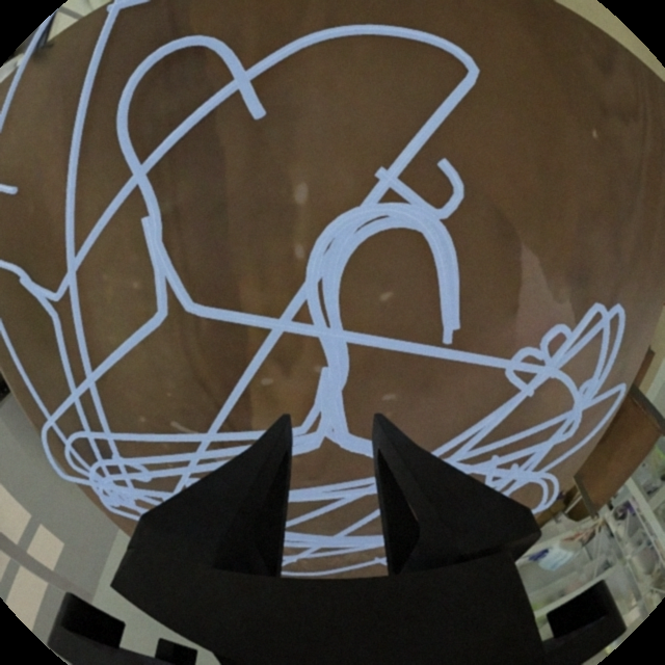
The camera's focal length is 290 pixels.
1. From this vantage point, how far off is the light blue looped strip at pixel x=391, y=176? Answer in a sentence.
The distance from the camera to the light blue looped strip at pixel x=391, y=176 is 9.8 cm.
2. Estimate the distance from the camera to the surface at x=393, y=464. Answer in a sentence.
The image puts the surface at x=393, y=464 at a depth of 8.0 cm.
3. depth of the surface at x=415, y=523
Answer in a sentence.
Seen from the camera, the surface at x=415, y=523 lies at a depth of 8.3 cm.
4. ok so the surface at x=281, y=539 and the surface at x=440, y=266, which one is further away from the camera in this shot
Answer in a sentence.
When the surface at x=281, y=539 and the surface at x=440, y=266 are compared by camera distance, the farther is the surface at x=440, y=266.
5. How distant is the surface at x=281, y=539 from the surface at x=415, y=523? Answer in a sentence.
From the surface at x=415, y=523 to the surface at x=281, y=539 it is 4.6 cm.
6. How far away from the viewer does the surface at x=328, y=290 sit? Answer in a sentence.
Along the camera's viewing axis, the surface at x=328, y=290 is 11.3 cm out.
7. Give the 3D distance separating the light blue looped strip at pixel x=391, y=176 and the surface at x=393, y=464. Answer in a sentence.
Measured in 3D, the distance from the light blue looped strip at pixel x=391, y=176 to the surface at x=393, y=464 is 10.0 cm.
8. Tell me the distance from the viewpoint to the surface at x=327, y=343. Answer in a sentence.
The camera sees the surface at x=327, y=343 at a depth of 11.8 cm.
